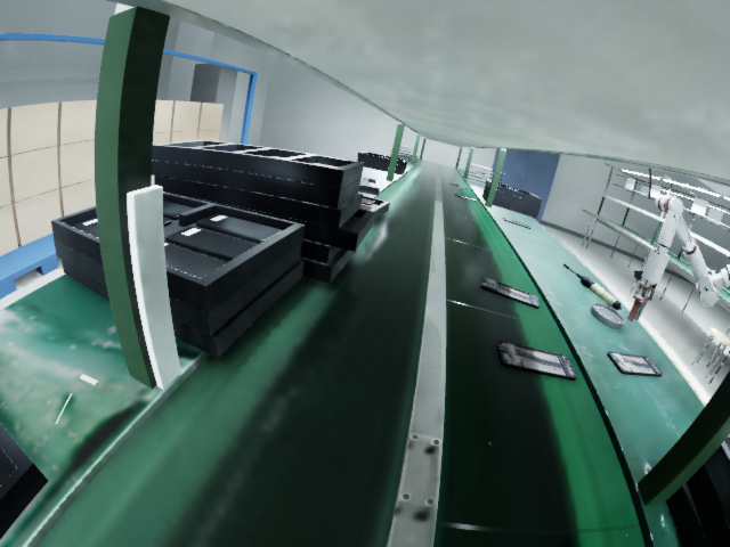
Depth estimate for the round grey tray at pixel <598, 312>, please. Answer in a sentence.
I'd estimate 73.6 centimeters.
Which has the larger depth value, the spot at <578, 429> or the spot at <379, 535>? Answer in a sentence.
The spot at <578, 429>, it's more distant.
Is distance camera to the spot at <129, 246> smaller than 40 centimeters? True or false?
True
How far is the spot at <332, 514> from me, looking through this camera? Answer in a sentence.
That's 25.2 centimeters.
checking depth order, the spot at <335, 506> or the spot at <556, 393> nearer the camera? Answer in a sentence.
It looks like the spot at <335, 506> is nearer.
From the camera, how far is the spot at <146, 540>? Tell me briefly.
Approximately 17.0 centimeters.
I need the actual distance from the spot at <335, 506> to the round grey tray at pixel <598, 312>, not the on-screen one. Tell me briefly.
Somewhere around 83.4 centimeters.
